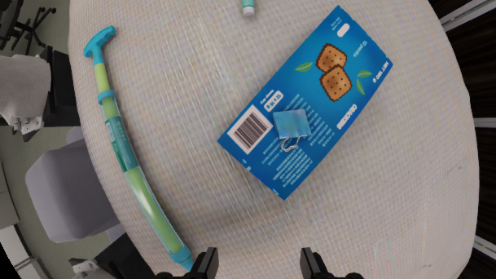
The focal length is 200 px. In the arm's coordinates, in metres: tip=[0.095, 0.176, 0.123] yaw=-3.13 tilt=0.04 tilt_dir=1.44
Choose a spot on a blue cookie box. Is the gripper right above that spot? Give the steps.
Blue cookie box: pixel (311, 77)
Going straight down, the gripper lands at: (260, 204)
Error right in the image ~ 0.055 m
Error up in the image ~ 0.158 m
Image right, in the arm's axes = (cos(yaw), sin(yaw)) = (cos(-3.13), sin(-3.13)) = (-1.000, -0.012)
Image up, in the arm's axes = (-sin(yaw), cos(yaw)) = (0.012, -1.000)
Move = error right * image right + error up * image up = 0.055 * (-1.000, -0.012) + 0.158 * (0.012, -1.000) = (-0.053, -0.159) m
New position = tip + move = (0.095, 0.176) + (-0.053, -0.159) = (0.042, 0.017) m
Distance to move = sqrt((-0.053)**2 + (-0.159)**2) = 0.168 m
Lined up (within 0.02 m)? 0.168 >= 0.02, so no
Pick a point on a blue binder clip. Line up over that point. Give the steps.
Blue binder clip: pixel (288, 130)
Going straight down, the gripper lands at: (260, 204)
Error right in the image ~ 0.029 m
Error up in the image ~ 0.106 m
Image right, in the arm's axes = (cos(yaw), sin(yaw)) = (cos(-3.13), sin(-3.13)) = (-1.000, -0.012)
Image up, in the arm's axes = (-sin(yaw), cos(yaw)) = (0.012, -1.000)
Move = error right * image right + error up * image up = 0.029 * (-1.000, -0.012) + 0.106 * (0.012, -1.000) = (-0.028, -0.106) m
New position = tip + move = (0.095, 0.176) + (-0.028, -0.106) = (0.067, 0.070) m
Distance to move = sqrt((-0.028)**2 + (-0.106)**2) = 0.110 m
Already lined up (within 0.02 m)? 0.110 >= 0.02, so no
